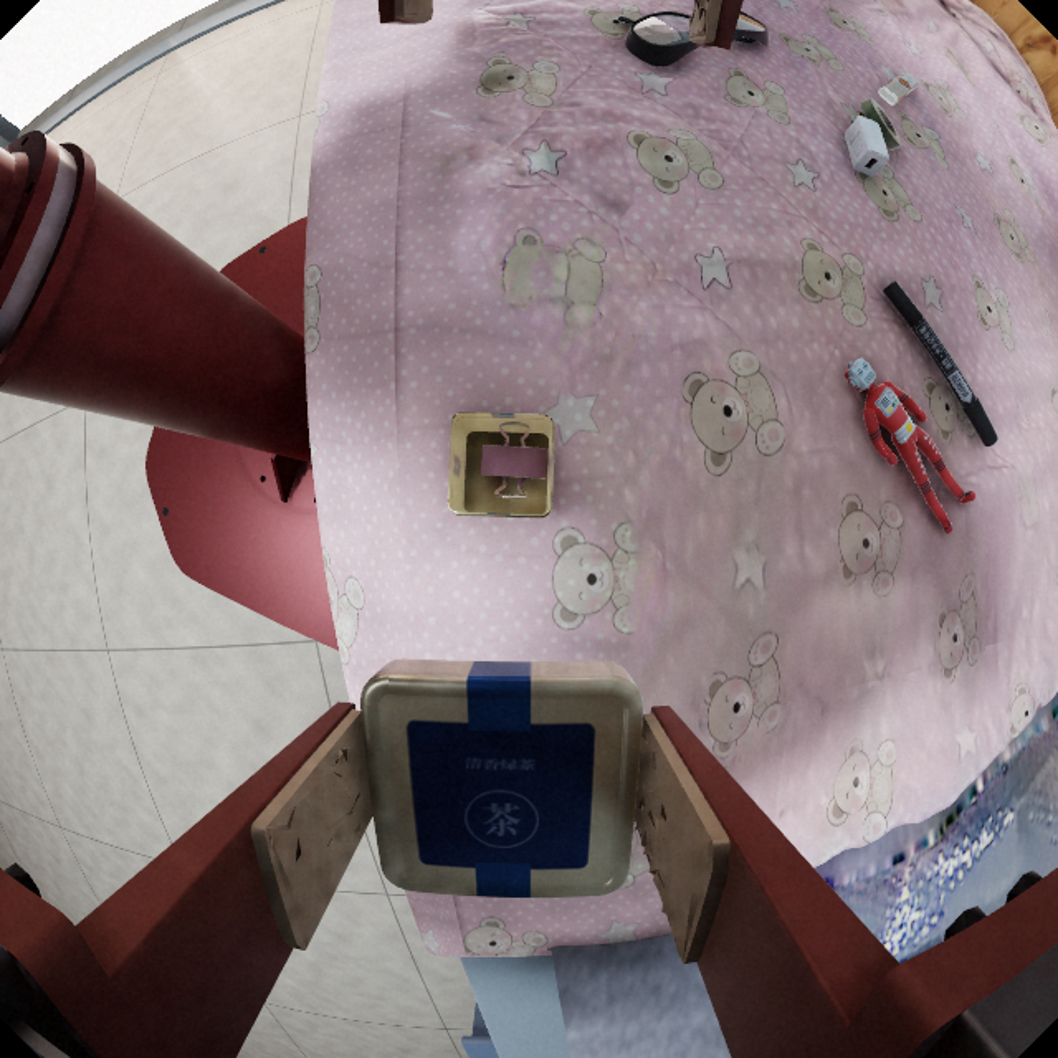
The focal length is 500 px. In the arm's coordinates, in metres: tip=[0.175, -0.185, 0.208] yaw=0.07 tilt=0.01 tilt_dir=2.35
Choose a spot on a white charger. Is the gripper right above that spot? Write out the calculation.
White charger: at (872, 147)
Spot straight below the gripper: (522, 600)
Offset right in the image ≈ 0.257 m
Offset up in the image ≈ 0.318 m
Image right, in the arm's axes = (cos(yaw), sin(yaw)) = (cos(0.07), sin(0.07)) = (0.998, 0.070)
Image up, in the arm's axes = (-sin(yaw), cos(yaw)) = (-0.070, 0.998)
Move = offset right * image right + offset up * image up = 0.257 * (0.998, 0.070) + 0.318 * (-0.070, 0.998) = (0.234, 0.335) m
Target = tip + move = (0.175, -0.185) + (0.234, 0.335) = (0.409, 0.150) m
Length of the move = sqrt(0.234^2 + 0.335^2) = 0.409 m
Lined up (within 0.02 m)? 0.409 >= 0.02, so no
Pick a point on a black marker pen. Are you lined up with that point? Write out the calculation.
Black marker pen: at (926, 334)
Spot straight below the gripper: (522, 600)
Offset right in the image ≈ 0.276 m
Offset up in the image ≈ 0.170 m
Image right, in the arm's axes = (cos(yaw), sin(yaw)) = (cos(0.07), sin(0.07)) = (0.998, 0.070)
Image up, in the arm's axes = (-sin(yaw), cos(yaw)) = (-0.070, 0.998)
Move = offset right * image right + offset up * image up = 0.276 * (0.998, 0.070) + 0.170 * (-0.070, 0.998) = (0.264, 0.189) m
Target = tip + move = (0.175, -0.185) + (0.264, 0.189) = (0.439, 0.004) m
Length of the move = sqrt(0.264^2 + 0.189^2) = 0.325 m
Lined up (within 0.02 m)? 0.325 >= 0.02, so no
